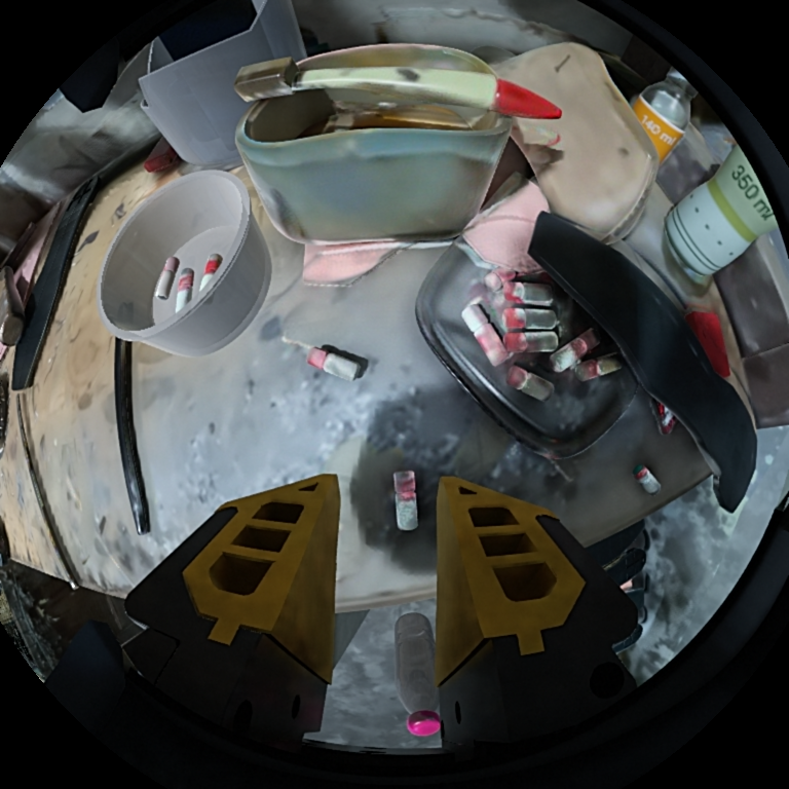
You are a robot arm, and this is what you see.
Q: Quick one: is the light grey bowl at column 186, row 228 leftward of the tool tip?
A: Yes.
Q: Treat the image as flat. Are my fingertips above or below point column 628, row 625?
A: Above.
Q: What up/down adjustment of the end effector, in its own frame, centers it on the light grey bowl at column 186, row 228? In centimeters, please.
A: up 8.6
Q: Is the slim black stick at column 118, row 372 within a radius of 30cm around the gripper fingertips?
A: Yes.
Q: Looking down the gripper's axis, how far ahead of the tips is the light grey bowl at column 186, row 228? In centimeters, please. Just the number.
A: 10.0
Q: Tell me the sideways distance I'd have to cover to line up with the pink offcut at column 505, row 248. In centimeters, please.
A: right 5.0
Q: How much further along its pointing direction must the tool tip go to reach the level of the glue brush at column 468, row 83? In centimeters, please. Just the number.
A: 5.3
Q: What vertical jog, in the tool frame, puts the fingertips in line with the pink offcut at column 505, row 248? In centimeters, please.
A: up 6.6
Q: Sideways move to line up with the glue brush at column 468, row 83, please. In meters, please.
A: right 0.028
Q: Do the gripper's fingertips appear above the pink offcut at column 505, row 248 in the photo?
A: No.
